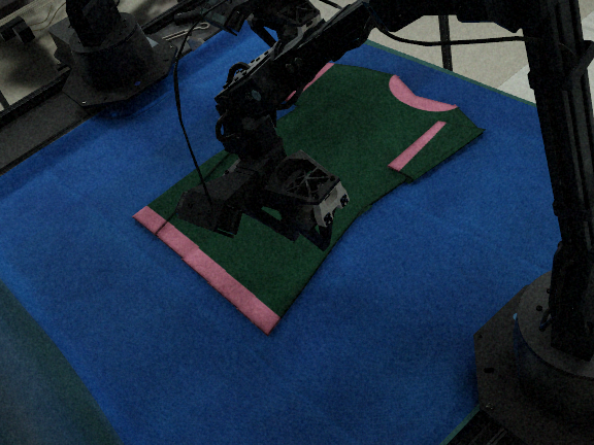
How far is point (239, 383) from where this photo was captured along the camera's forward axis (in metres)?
0.81

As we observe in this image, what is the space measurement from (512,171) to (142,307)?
1.693 ft

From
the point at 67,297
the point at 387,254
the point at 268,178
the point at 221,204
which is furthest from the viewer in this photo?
the point at 67,297

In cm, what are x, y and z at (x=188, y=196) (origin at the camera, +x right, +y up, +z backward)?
(-11.2, 2.7, -72.9)

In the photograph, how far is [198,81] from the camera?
1267 mm

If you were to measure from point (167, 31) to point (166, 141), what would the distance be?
14.36 inches

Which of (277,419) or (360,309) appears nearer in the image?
(277,419)

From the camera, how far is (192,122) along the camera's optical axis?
1.19 m

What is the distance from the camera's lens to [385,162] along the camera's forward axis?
3.296ft

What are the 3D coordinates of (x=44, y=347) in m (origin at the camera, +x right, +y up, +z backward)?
(-0.309, -0.154, -0.868)

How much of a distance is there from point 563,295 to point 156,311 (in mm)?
529

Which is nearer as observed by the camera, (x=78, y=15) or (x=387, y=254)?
(x=387, y=254)

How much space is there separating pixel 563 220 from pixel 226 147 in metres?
0.36

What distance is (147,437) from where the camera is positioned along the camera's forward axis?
2.588 ft

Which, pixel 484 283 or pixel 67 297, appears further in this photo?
pixel 67 297

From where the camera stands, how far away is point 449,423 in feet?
2.35

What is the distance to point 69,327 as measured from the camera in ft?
3.05

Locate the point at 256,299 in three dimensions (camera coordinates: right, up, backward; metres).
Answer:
(-0.051, -0.096, -0.885)

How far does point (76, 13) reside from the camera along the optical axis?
114.2 centimetres

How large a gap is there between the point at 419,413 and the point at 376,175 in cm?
36.4

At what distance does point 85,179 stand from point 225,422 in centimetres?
53.3

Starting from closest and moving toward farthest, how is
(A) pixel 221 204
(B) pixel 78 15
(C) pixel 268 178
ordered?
1. (A) pixel 221 204
2. (C) pixel 268 178
3. (B) pixel 78 15

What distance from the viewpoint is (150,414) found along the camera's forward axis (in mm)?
809
